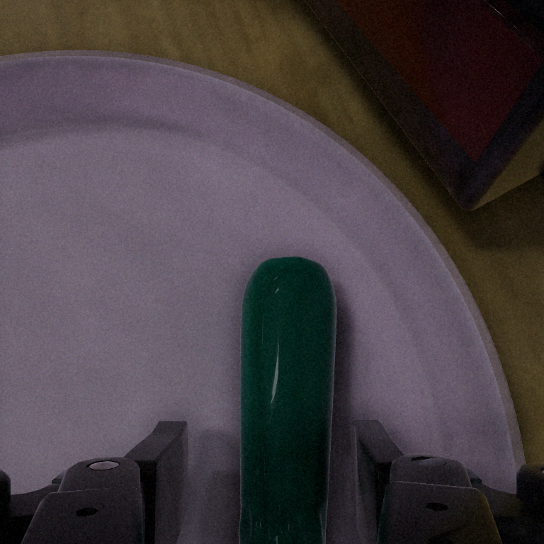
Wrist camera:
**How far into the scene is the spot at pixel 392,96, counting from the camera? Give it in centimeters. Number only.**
14.7

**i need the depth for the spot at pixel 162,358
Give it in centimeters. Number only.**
15.4

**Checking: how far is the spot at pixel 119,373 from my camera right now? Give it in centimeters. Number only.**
15.3

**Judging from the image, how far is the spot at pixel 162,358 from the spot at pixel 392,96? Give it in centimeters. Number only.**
9.9

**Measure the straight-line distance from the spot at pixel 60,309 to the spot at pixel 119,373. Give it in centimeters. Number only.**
2.8

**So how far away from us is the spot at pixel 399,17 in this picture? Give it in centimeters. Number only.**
12.7

